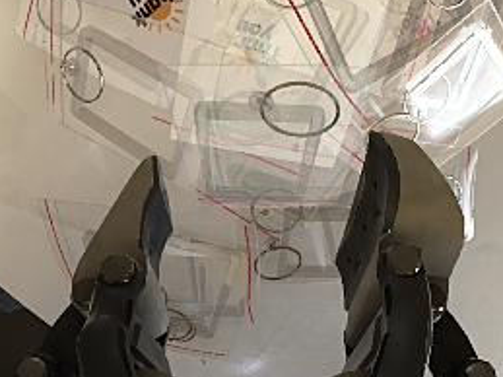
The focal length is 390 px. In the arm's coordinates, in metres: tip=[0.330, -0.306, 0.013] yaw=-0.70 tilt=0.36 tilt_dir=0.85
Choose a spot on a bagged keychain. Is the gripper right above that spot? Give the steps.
Bagged keychain: at (261, 133)
Spot straight below the gripper: (258, 145)
Offset right in the picture ≈ 0.001 m
Offset up in the picture ≈ 0.007 m
Picture right, in the arm's axes = (cos(yaw), sin(yaw)) = (cos(-0.70), sin(-0.70)) = (0.765, -0.644)
Picture up, in the arm's axes = (-sin(yaw), cos(yaw)) = (0.644, 0.765)
Move = offset right * picture right + offset up * picture up = 0.001 * (0.765, -0.644) + 0.007 * (0.644, 0.765) = (0.005, 0.005) m
Goal = tip + move = (0.330, -0.306) + (0.005, 0.005) = (0.335, -0.301) m
Length of the move = sqrt(0.005^2 + 0.005^2) = 0.007 m
Lined up (within 0.02 m)? 0.007 < 0.02, so yes
